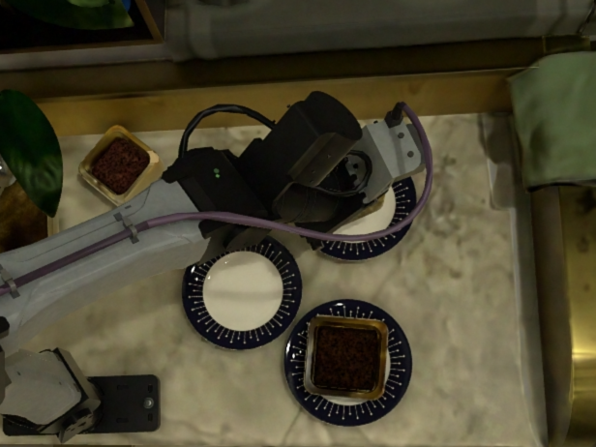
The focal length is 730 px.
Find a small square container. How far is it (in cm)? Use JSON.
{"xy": [342, 361], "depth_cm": 84.3}
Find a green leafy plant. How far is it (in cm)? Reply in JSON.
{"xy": [12, 137], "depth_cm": 53.9}
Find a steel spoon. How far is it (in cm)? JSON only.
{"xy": [1, 180], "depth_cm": 98.9}
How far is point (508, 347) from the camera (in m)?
0.86
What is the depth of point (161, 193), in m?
0.56
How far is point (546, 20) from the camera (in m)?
0.77
